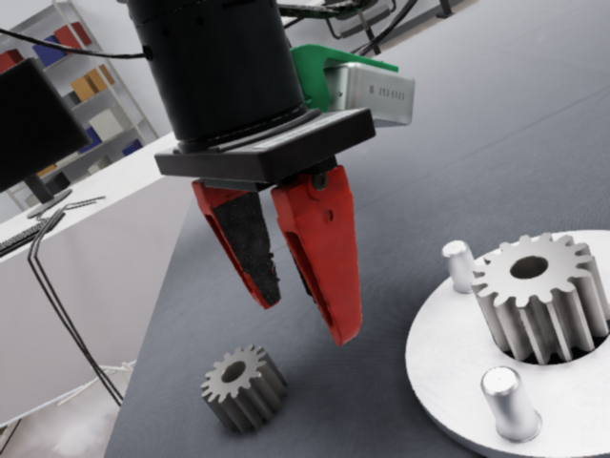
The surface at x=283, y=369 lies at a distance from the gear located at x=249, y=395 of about 4.1 cm.
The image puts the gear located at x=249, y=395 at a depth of 27.5 cm.
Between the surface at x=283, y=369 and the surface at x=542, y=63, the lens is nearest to the surface at x=283, y=369.
